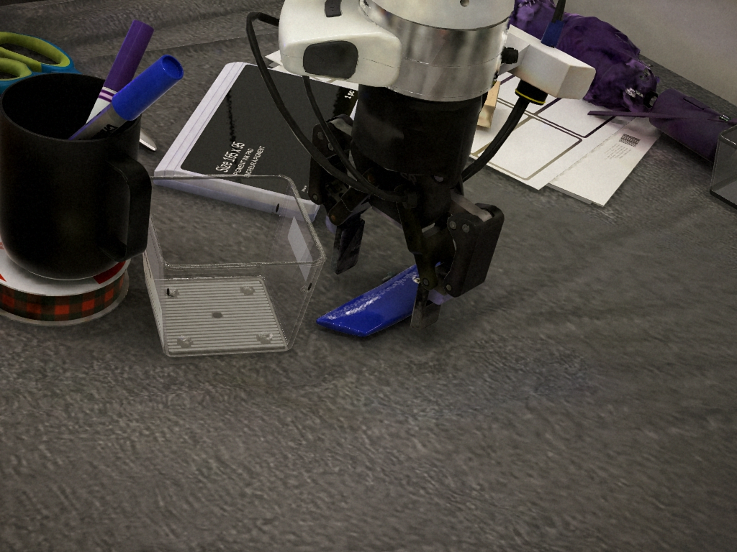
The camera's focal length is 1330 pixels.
From the camera, how far is the blue box cutter @ column 381, row 315?
87.4 centimetres from the camera.
How far is pixel column 354, row 428 from me, looking through this camera?
It's 79.8 centimetres away.
How much distance separates the camera from the clear empty plastic container @ column 255, row 280?
About 78.9 centimetres.
camera distance: pixel column 25, row 83 less than pixel column 692, row 171?
Yes
